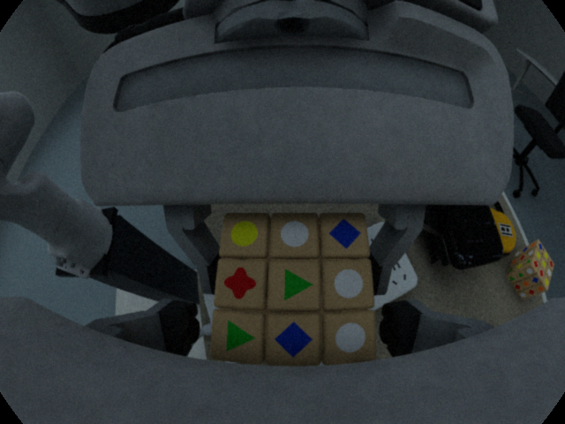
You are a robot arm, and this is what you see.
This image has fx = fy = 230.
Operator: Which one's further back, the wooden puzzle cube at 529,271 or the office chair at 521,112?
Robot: The office chair is further.
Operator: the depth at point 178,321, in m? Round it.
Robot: It's 0.07 metres away.
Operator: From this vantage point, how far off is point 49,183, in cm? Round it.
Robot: 27 centimetres from the camera.
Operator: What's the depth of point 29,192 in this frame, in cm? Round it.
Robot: 21 centimetres.
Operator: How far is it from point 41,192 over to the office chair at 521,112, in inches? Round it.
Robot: Roughly 90 inches.
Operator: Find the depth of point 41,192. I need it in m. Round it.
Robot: Somewhere near 0.24 metres.
